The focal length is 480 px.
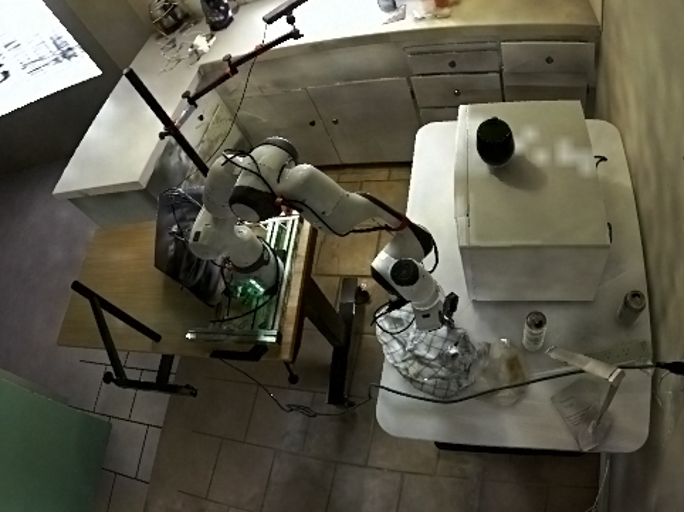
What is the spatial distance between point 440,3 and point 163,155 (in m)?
1.418

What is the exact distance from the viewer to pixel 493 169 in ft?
4.086

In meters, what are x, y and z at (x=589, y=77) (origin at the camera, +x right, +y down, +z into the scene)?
(1.094, -0.805, 1.841)

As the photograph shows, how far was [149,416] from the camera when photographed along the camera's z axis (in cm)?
240.5

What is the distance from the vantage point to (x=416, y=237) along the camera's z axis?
1.178 m

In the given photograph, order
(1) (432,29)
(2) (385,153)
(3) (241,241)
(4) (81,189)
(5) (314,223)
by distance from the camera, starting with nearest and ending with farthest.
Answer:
(5) (314,223)
(3) (241,241)
(1) (432,29)
(4) (81,189)
(2) (385,153)

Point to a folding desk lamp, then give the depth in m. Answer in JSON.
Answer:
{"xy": [593, 434], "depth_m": 1.053}

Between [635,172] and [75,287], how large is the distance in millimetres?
1839

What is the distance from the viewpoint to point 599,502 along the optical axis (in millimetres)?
1531

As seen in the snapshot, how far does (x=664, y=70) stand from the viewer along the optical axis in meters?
0.992

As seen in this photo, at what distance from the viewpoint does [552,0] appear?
1730 millimetres

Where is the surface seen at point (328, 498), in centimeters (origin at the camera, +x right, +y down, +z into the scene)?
(-5.2, 105.8, 191.4)

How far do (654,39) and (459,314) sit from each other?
988 mm

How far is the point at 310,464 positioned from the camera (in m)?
2.021

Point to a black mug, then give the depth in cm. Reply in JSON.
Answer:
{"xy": [490, 146], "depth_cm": 116.7}

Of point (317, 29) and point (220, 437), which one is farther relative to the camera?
point (220, 437)

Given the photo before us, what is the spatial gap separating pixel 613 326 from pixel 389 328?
675 mm

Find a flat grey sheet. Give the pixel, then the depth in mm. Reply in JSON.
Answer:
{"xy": [574, 396], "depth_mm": 1160}

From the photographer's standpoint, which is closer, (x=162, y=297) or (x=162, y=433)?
(x=162, y=297)

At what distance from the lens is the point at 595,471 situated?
5.357 ft

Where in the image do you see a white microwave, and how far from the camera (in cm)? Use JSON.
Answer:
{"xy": [556, 227], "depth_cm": 109.8}
